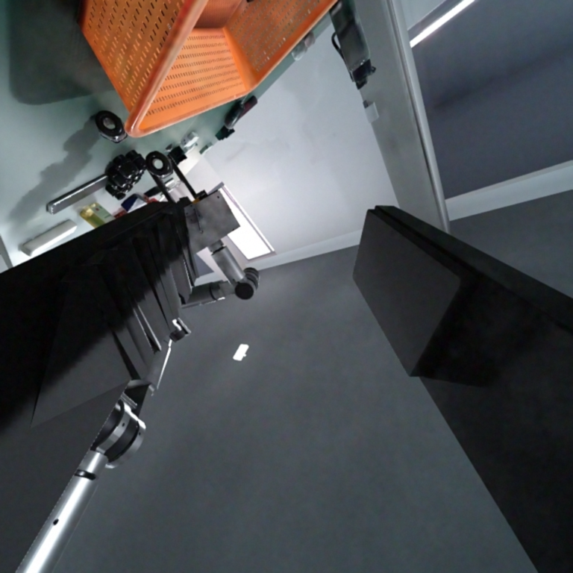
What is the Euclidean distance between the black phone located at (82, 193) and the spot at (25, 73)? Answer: about 44.2 centimeters
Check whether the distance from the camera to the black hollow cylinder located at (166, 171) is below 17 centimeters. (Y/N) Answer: N
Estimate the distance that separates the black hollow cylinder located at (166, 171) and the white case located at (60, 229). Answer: about 59.3 centimeters
